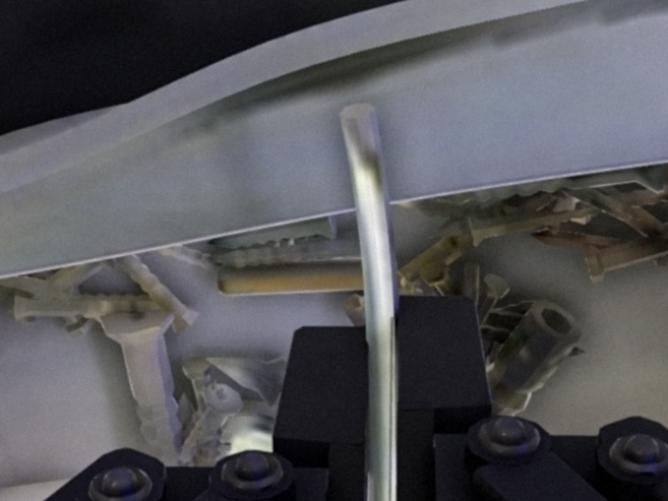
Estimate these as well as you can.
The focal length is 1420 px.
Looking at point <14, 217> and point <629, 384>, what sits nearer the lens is point <14, 217>.
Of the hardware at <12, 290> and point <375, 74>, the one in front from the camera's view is point <375, 74>.
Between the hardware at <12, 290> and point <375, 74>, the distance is 10.4 cm.
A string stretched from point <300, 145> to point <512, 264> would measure 8.4 cm.
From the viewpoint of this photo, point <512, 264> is 22.1 cm away.
